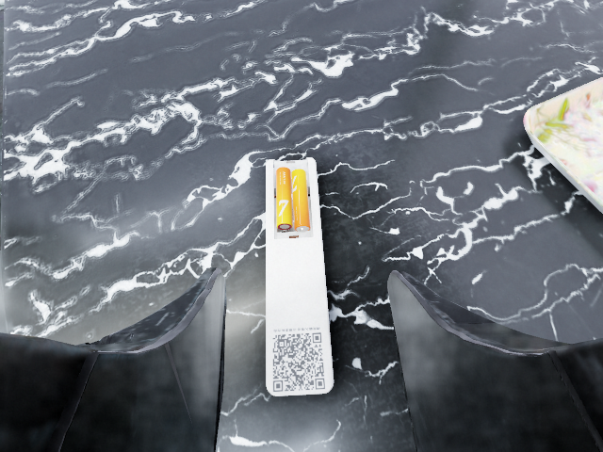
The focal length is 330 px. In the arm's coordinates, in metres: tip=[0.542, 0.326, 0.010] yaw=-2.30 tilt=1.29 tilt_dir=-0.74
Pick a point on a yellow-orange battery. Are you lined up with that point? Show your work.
Yellow-orange battery: at (300, 201)
Where the gripper would land if lowered straight down: (307, 295)
Offset right in the picture ≈ -0.004 m
Offset up in the picture ≈ 0.059 m
Picture right, in the arm's axes = (cos(yaw), sin(yaw)) = (cos(-2.30), sin(-2.30)) = (-0.666, -0.746)
Picture up, in the arm's axes = (-sin(yaw), cos(yaw)) = (0.746, -0.666)
Move = offset right × picture right + offset up × picture up = -0.004 × (-0.666, -0.746) + 0.059 × (0.746, -0.666) = (0.047, -0.036) m
New position = tip + move = (0.542, 0.326) + (0.047, -0.036) = (0.589, 0.290) m
Length of the move = √(0.047² + (-0.036)²) = 0.059 m
Lined up (within 0.02 m)? 0.059 ≥ 0.02, so no
